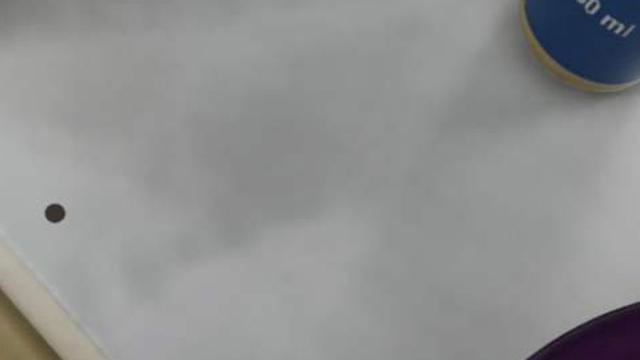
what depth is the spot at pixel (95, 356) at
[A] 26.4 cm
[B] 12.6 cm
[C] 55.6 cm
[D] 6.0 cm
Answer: A
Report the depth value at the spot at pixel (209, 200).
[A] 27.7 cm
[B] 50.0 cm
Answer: A
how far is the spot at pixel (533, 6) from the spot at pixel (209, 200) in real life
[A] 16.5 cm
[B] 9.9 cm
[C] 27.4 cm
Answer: B
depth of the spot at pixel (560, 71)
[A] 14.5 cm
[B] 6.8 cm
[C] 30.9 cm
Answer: C
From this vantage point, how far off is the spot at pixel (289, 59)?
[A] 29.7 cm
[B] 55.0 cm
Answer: A
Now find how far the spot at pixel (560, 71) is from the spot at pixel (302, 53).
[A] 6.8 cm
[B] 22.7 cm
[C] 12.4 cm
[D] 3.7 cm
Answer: A
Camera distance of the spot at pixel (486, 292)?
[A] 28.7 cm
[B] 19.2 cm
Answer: A
